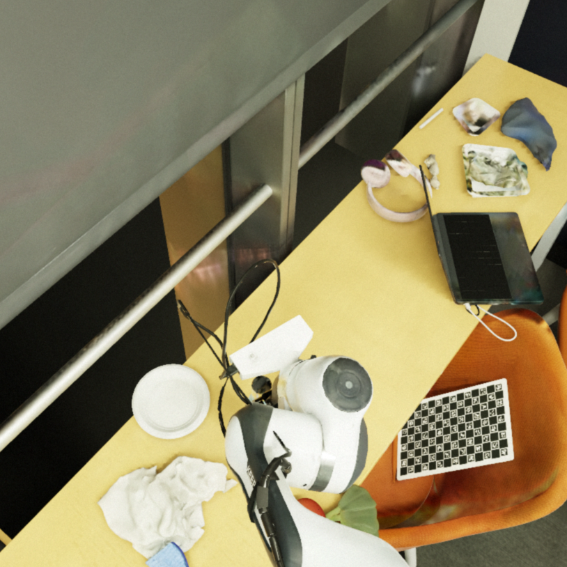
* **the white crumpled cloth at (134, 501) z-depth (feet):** 4.6
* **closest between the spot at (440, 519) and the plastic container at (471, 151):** spot at (440, 519)
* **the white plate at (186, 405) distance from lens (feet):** 5.0
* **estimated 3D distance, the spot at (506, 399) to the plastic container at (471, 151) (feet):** 2.3
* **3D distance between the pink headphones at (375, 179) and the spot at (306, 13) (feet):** 2.2
